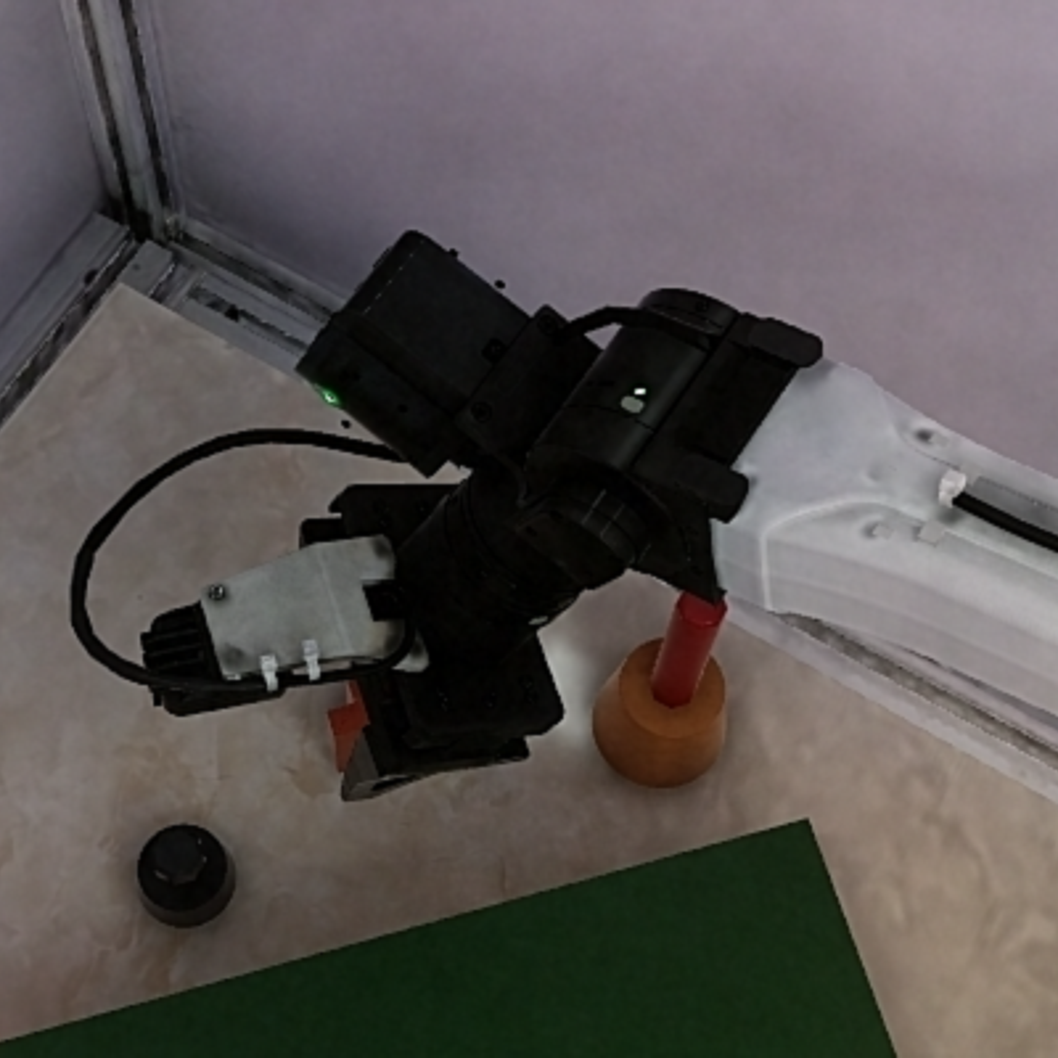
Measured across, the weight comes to 4 cm.
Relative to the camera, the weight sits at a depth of 85 cm.
